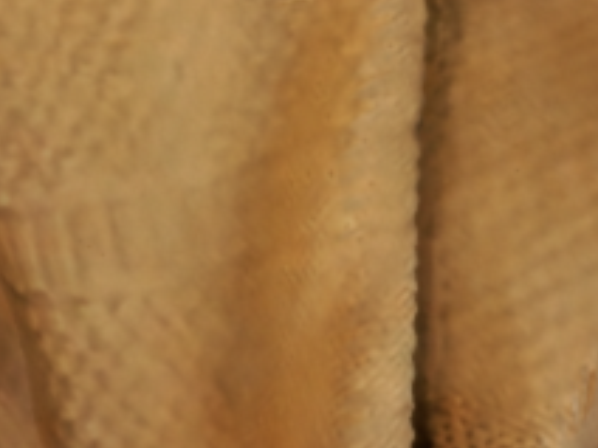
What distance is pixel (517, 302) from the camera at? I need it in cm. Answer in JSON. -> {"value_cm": 15.9}
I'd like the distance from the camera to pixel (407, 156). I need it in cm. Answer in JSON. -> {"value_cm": 16.2}
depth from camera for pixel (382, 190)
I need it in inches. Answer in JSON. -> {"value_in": 6.3}
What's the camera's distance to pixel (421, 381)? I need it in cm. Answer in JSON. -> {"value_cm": 16.9}
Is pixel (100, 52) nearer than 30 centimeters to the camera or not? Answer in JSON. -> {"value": true}
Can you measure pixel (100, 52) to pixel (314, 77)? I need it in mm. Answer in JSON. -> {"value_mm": 34}
